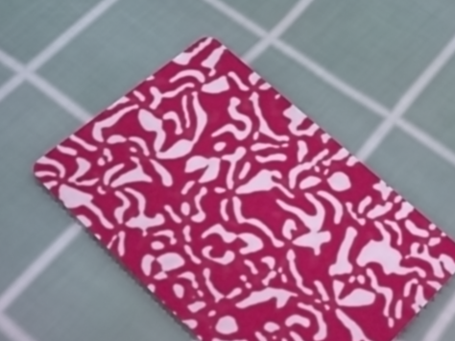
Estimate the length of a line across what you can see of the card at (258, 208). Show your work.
Physical span ≈ 5.6 cm
Edges: (164, 304), (330, 136)
Apparent span = √((330 − 164)² + (304 − 136)²) = 236 px
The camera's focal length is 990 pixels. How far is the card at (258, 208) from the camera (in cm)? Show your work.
Depth = focal length × physical span ÷ apparent span = 990 × 5.6 ÷ 236 = 23.5 cm
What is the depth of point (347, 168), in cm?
23.4
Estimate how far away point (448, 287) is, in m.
0.22
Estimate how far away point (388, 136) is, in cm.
24.2
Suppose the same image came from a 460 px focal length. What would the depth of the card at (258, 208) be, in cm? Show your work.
Depth = focal length × physical span ÷ apparent span = 460 × 5.6 ÷ 236 = 10.9 cm
